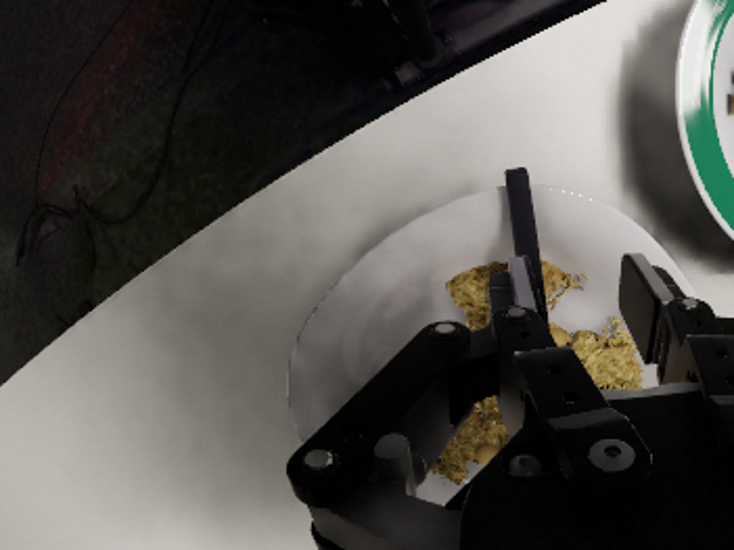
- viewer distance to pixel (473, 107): 230 mm
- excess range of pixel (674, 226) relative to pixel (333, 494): 145 mm
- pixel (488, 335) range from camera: 122 mm
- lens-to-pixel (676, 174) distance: 217 mm
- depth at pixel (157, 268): 288 mm
